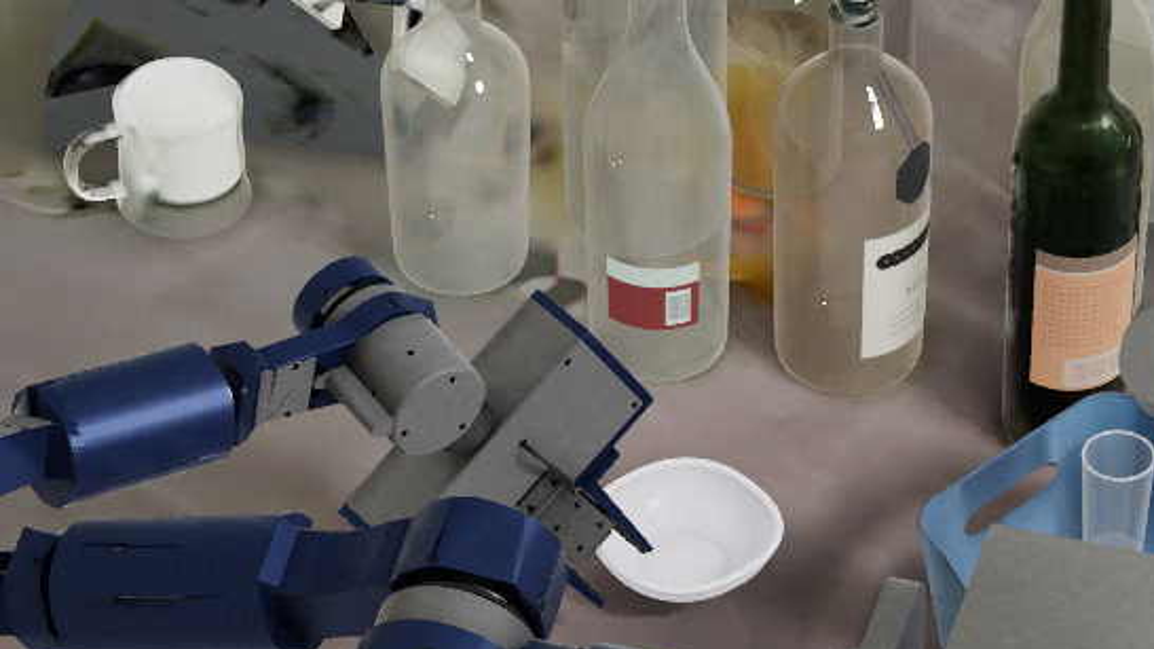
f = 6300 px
Can you tell how far the white mug is from the camera? (in m) Round it. Tell me briefly.
Answer:
Approximately 3.6 m.
Determine the physical width of the white mug. (in m) Round it. Tell me briefly.
Answer:
Close to 0.1 m.
What distance separates the white mug near x=176, y=117 from the clear bottle near x=480, y=237? (in m) Round it. Tell me briefly.
Answer:
0.2 m or so.
